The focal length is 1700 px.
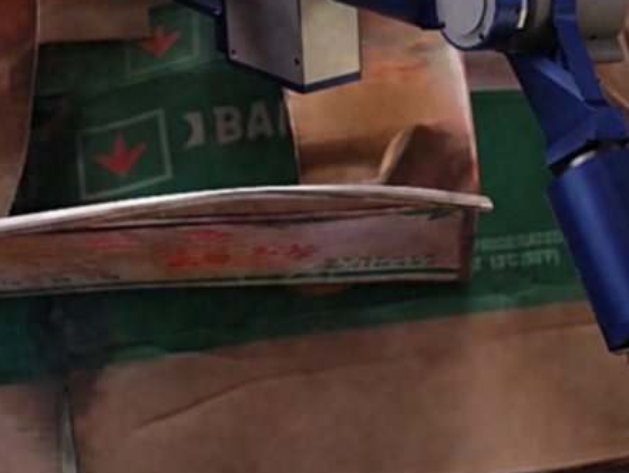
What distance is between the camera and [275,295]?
130.3 cm

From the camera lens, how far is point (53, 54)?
1373 millimetres

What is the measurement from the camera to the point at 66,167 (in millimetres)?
1339

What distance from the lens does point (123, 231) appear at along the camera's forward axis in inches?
44.66

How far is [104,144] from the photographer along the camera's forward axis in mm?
1340

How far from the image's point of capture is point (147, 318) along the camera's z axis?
4.290 feet

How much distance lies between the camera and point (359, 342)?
1304 millimetres

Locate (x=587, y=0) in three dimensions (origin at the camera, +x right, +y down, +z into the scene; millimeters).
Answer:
(142, -123, 876)

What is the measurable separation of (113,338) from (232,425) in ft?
0.367

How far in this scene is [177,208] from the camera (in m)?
1.088

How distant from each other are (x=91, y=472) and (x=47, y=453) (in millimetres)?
36

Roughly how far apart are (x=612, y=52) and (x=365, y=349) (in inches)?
18.17

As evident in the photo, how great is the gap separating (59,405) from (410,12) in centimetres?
53.0

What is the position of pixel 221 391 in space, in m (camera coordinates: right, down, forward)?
(-0.069, 0.116, 1.298)

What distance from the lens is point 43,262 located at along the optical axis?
1.211m

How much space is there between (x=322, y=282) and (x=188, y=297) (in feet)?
0.335

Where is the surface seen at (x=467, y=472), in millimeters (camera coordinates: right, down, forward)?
(116, 179, 1296)

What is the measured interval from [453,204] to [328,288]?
327 mm
